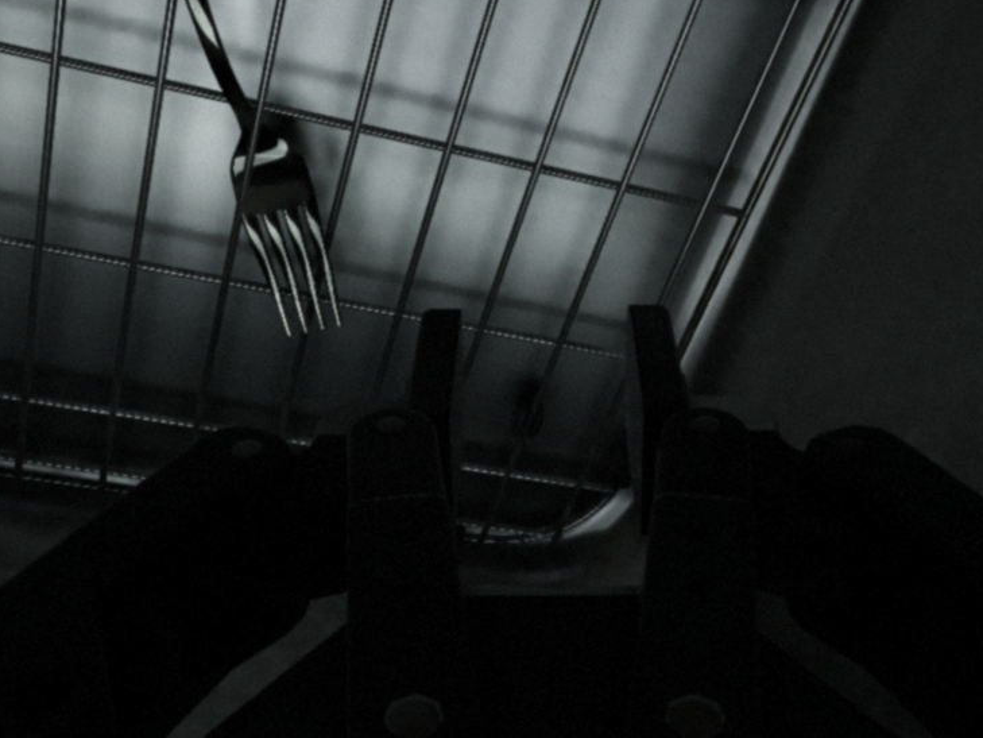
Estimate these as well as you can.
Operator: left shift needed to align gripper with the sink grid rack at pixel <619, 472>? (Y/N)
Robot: N.
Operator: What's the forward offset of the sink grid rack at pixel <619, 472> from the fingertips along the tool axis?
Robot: 178 mm.
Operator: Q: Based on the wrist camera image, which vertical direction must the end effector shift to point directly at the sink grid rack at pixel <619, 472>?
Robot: Down.
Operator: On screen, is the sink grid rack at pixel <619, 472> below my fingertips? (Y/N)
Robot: Y.
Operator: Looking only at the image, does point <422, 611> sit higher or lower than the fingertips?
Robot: Lower.
